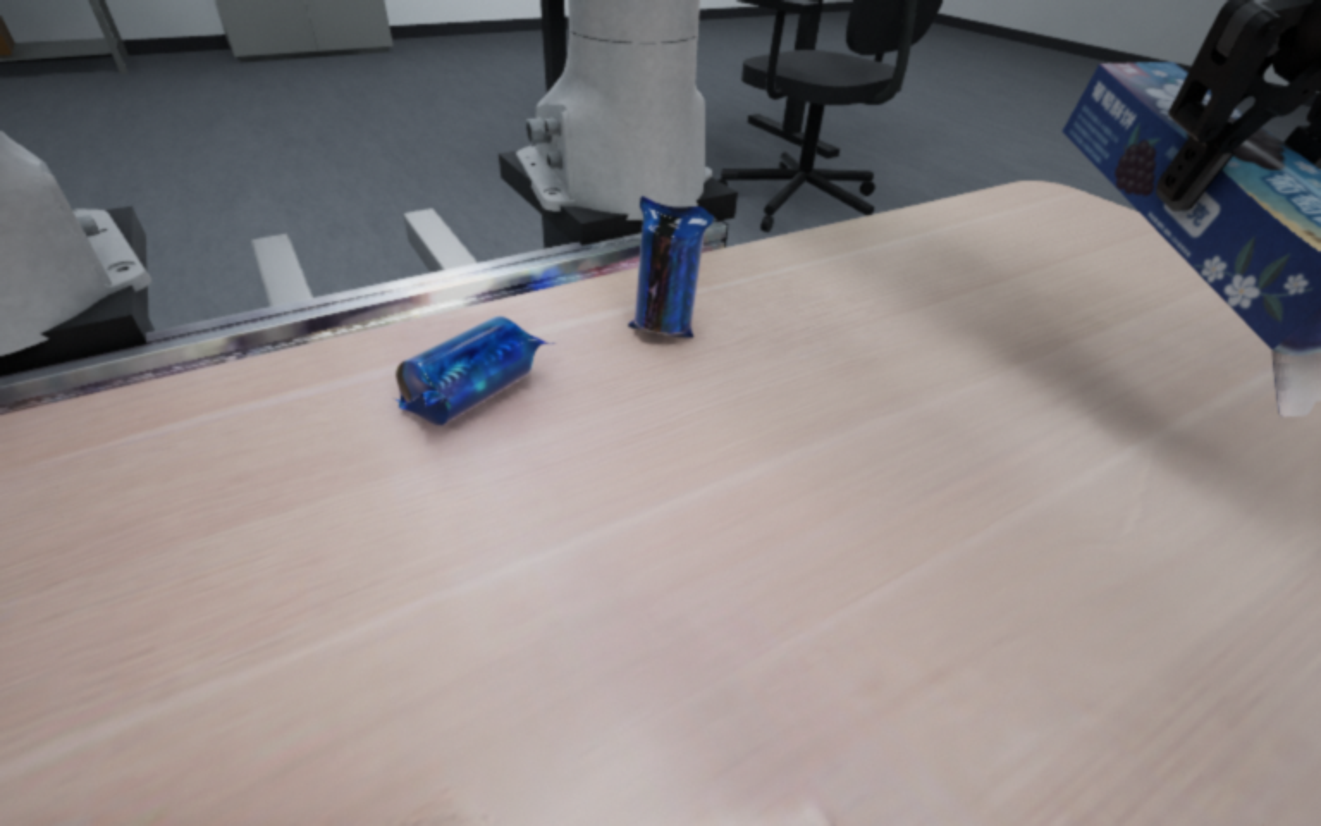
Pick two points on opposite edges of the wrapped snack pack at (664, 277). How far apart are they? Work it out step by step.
True size ≈ 8.6 cm
Opposite edges: (655, 331), (677, 206)
Size in pixels = √((677 − 655)² + (331 − 206)²) = 127 px
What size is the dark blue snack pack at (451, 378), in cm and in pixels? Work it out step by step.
True size ≈ 9.3 cm
Opposite edges: (399, 405), (534, 337)
Size in pixels = √((534 − 399)² + (405 − 337)²) = 151 px
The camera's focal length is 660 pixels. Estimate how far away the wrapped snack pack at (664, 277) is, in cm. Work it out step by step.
Distance from the camera = focal length × true size / size in pixels = 660 × 8.6 / 127 = 44.7 cm
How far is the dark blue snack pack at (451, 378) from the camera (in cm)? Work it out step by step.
Distance from the camera = focal length × true size / size in pixels = 660 × 9.3 / 151 = 40.6 cm
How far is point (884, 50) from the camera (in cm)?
203.5
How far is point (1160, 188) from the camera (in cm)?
37.2
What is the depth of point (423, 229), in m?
0.600
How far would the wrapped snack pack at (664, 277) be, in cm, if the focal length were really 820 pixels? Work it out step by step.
Distance from the camera = focal length × true size / size in pixels = 820 × 8.6 / 127 = 55.5 cm
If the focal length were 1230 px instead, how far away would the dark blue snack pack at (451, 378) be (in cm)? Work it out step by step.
Distance from the camera = focal length × true size / size in pixels = 1230 × 9.3 / 151 = 75.8 cm
